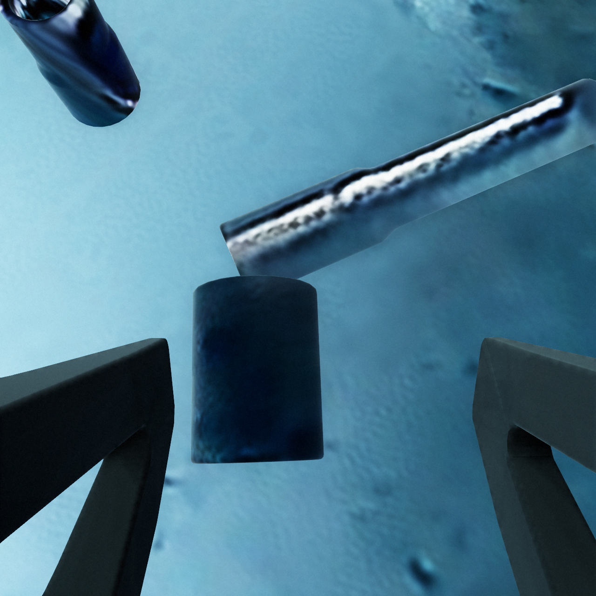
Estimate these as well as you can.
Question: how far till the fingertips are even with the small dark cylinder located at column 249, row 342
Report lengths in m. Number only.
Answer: 0.010

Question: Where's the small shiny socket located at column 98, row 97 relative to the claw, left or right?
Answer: left

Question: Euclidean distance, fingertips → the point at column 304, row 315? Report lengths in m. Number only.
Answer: 0.018

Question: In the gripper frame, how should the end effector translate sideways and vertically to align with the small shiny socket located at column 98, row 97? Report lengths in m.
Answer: left: 0.047, then up: 0.036

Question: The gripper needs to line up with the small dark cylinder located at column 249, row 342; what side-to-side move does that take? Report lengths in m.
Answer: left: 0.012

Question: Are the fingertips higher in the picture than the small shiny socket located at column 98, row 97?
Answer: no

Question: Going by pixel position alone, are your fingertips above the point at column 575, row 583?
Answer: yes

